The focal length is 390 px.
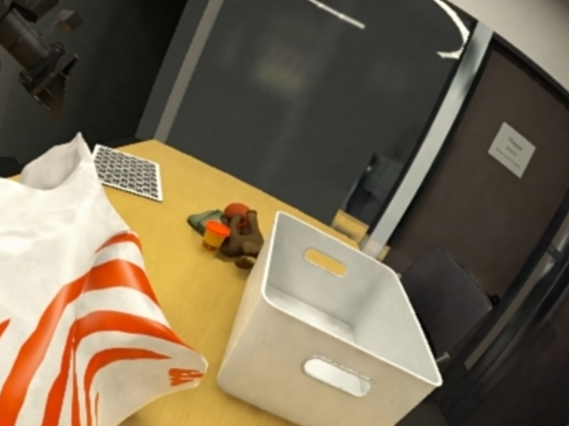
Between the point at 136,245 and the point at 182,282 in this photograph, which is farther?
the point at 182,282

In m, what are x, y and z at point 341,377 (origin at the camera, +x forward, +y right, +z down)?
(0.667, 0.113, 0.289)

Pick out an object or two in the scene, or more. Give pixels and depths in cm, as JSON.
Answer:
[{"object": "white bin", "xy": [344, 390], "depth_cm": 47.5}]

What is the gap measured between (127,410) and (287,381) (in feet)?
0.72

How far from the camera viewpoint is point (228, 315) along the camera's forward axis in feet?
2.21

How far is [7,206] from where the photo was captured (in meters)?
0.26

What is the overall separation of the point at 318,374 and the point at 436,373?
8.60 inches

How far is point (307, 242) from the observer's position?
0.81 m

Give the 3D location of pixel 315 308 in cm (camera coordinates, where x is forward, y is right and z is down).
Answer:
(84.8, 7.1, 20.6)

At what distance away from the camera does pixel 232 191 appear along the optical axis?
53.62 inches

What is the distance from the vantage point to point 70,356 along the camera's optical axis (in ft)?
0.72

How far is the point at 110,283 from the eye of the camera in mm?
287

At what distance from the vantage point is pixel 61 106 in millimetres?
583

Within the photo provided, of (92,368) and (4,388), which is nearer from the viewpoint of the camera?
(4,388)

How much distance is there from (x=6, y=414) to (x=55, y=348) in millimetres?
55

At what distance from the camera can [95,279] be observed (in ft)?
0.92

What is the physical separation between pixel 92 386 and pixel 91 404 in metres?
0.01

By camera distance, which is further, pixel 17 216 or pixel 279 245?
pixel 279 245
